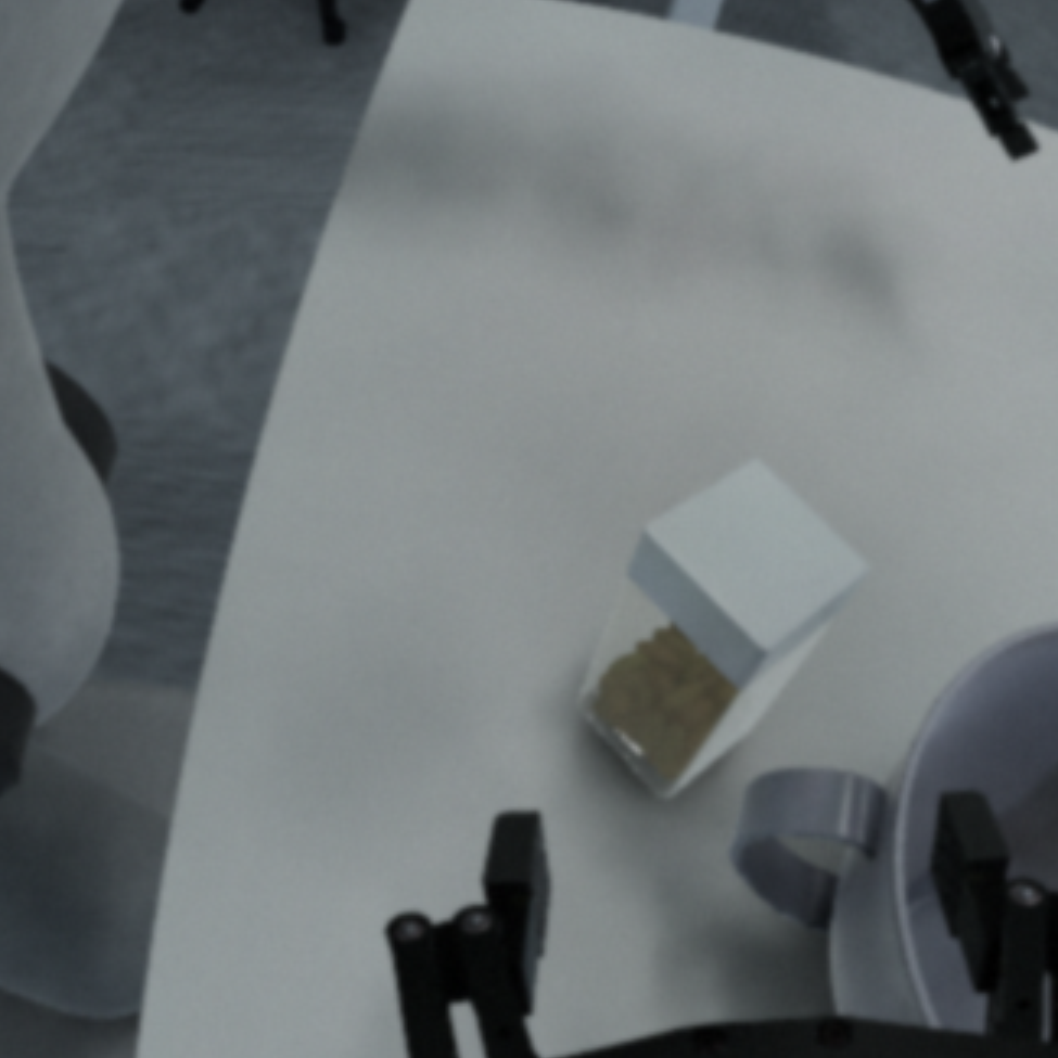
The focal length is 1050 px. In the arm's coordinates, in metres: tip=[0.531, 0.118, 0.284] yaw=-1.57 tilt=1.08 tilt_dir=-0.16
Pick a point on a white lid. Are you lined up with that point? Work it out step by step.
White lid: at (766, 587)
Going straight down, the gripper lands at: (543, 1047)
Offset right in the picture ≈ 0.049 m
Offset up in the picture ≈ 0.125 m
Picture right, in the arm's axes = (cos(yaw), sin(yaw)) = (cos(-1.57), sin(-1.57)) = (0.001, -1.000)
Picture up, in the arm's axes = (-sin(yaw), cos(yaw)) = (1.000, 0.001)
Move = offset right × picture right + offset up × picture up = 0.049 × (0.001, -1.000) + 0.125 × (1.000, 0.001) = (0.125, -0.049) m
New position = tip + move = (0.531, 0.118) + (0.125, -0.049) = (0.656, 0.069) m
Distance to move = √(0.125² + (-0.049)²) = 0.134 m
Lined up (within 0.02 m)? 0.134 ≥ 0.02, so no
